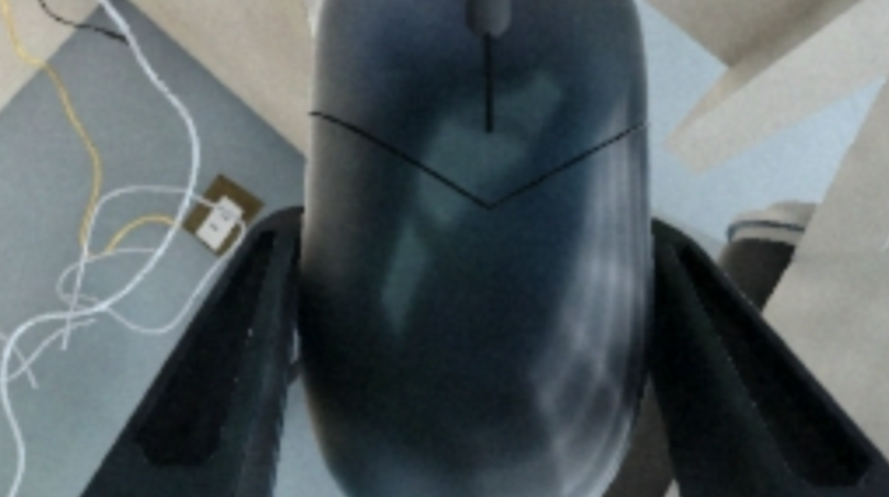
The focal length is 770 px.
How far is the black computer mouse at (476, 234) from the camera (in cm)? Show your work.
Physical size: about 4.8 cm
Edge pixels: (301, 234), (650, 234)
Apparent size = 650 - 301 = 349 px
Depth = focal length * physical size / apparent size = 770 * 4.8 / 349 = 10.6 cm
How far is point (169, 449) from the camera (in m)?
0.086
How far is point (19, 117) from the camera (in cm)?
116.8
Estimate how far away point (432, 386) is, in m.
0.099
